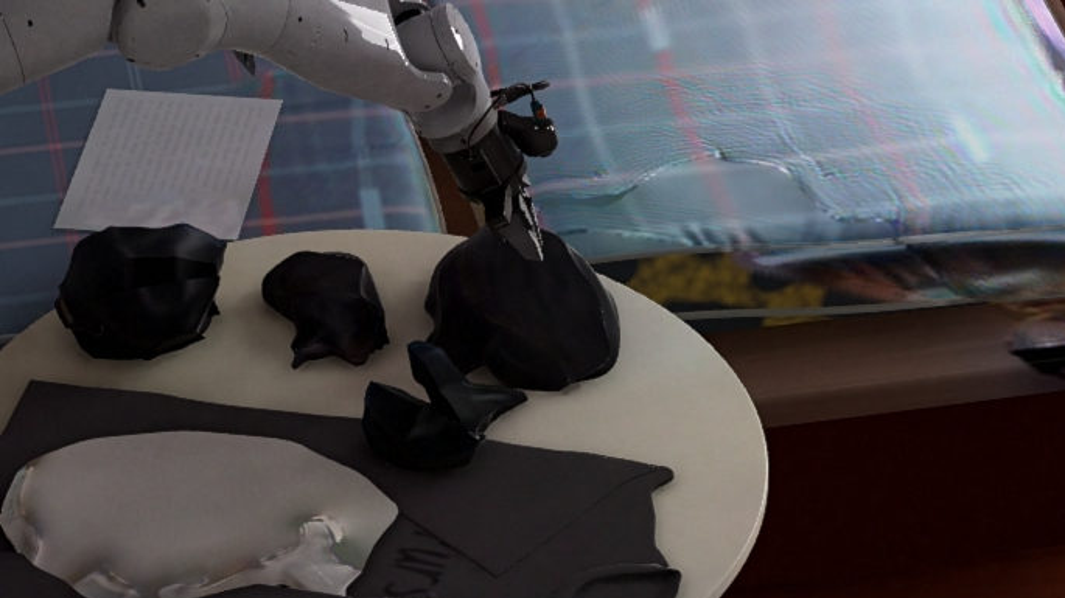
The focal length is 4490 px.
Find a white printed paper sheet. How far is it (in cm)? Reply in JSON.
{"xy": [173, 177], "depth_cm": 514.3}
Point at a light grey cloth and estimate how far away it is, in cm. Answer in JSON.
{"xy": [243, 535], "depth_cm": 424.0}
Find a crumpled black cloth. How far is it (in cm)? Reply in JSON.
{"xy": [341, 299], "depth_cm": 454.6}
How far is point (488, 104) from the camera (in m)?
4.407
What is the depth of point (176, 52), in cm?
416.9
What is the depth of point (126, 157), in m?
5.177
